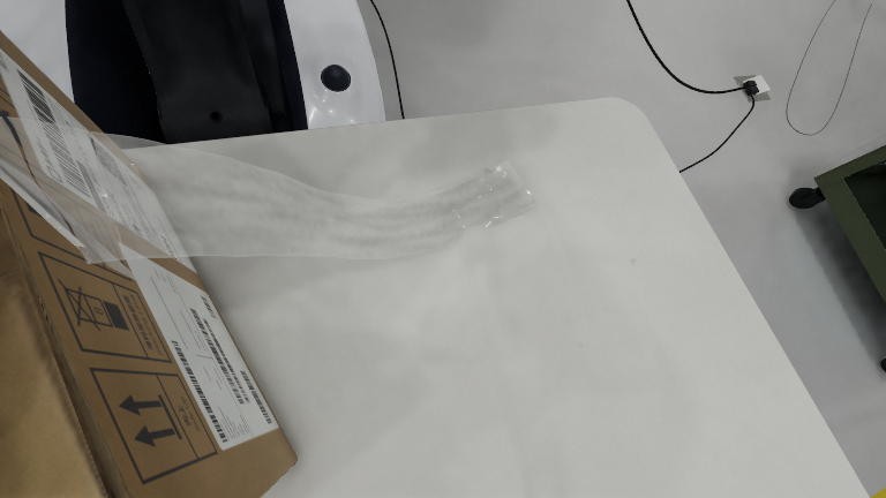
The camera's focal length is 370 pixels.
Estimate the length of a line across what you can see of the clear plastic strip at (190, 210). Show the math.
Real size: about 23.5 cm
Endpoints: (19, 195), (459, 234)
Size in pixels = sqrt((459 - 19)^2 + (234 - 195)^2) = 442 px
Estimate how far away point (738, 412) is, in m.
0.292
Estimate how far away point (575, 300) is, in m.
0.303
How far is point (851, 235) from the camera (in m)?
1.137
